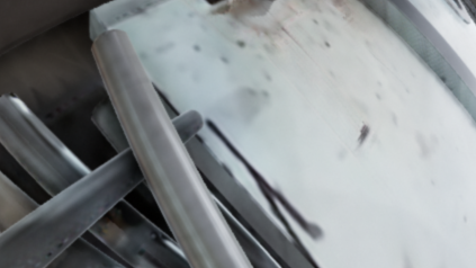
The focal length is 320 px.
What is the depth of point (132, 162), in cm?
8.2
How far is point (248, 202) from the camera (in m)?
0.106
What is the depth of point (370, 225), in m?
0.121
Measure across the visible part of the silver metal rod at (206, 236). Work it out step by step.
True size: about 1.4 cm
Endpoints: (181, 251), (228, 224)
Size in pixels = sqrt((228 - 181)^2 + (251 - 224)^2) = 54 px
